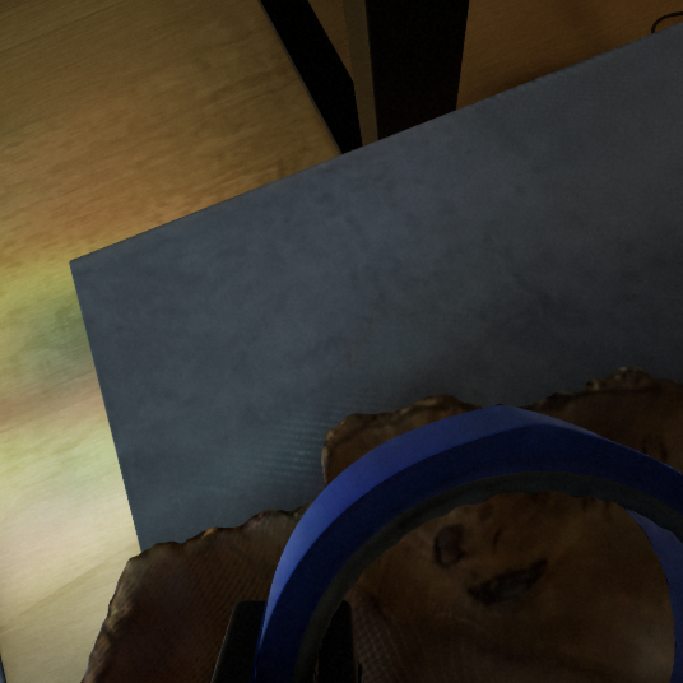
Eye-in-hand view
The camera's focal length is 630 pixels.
Operator: Compare the depth of the surface at (x=286, y=153) and the surface at (x=538, y=207); which is closer to the camera?
1: the surface at (x=538, y=207)
2: the surface at (x=286, y=153)
Robot: 1
Operator: What is the depth value of the surface at (x=297, y=89)?
1: 114.5 cm
2: 224.5 cm
3: 314.4 cm
4: 160.3 cm
Robot: 1
Operator: I'm checking: the surface at (x=418, y=660) further than 30 cm from the camera?
1: Yes
2: No
Robot: 2
Operator: Need depth of the surface at (x=130, y=80) from the camera.
1: 119.1 cm
2: 74.0 cm
Robot: 1
